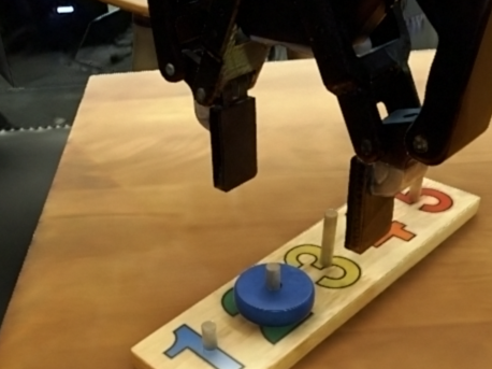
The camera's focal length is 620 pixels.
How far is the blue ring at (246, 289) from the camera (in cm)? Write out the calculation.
Real size ≈ 3.8 cm
Edges: (233, 294), (315, 294)
Apparent size = 315 − 233 = 82 px
Depth = focal length × real size / apparent size = 620 × 3.8 / 82 = 28.7 cm
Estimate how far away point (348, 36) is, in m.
0.186
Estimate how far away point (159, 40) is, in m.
0.252
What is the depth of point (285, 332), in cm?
27.9
